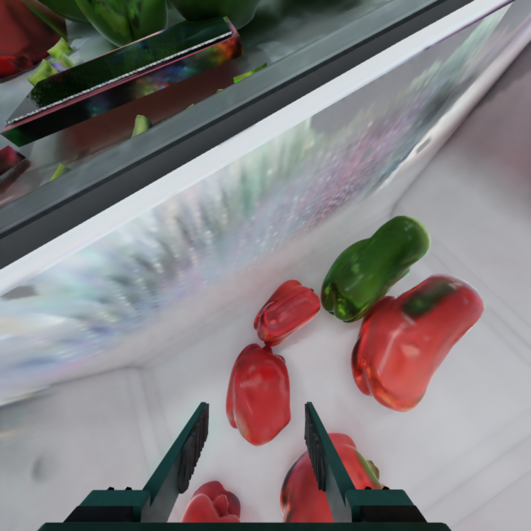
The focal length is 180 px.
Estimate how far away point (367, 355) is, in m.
0.192
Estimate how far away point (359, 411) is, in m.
0.225
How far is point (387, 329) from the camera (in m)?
0.196
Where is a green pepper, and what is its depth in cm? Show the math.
Position in the image: (355, 281)
Endpoints: (352, 244), (392, 286)
Size in the image = √((392 - 352)² + (286 - 244)²) = 58 px
Physical size ≈ 6.6 cm
Distance = focal length · physical size / size in the image = 180 · 6.6 / 58 = 20.5 cm
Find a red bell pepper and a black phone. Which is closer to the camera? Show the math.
Red bell pepper: pixel (257, 403), depth ≈ 18.4 cm
Black phone: pixel (75, 93), depth ≈ 11.9 cm
Depths: 11.9 < 18.4
Answer: black phone
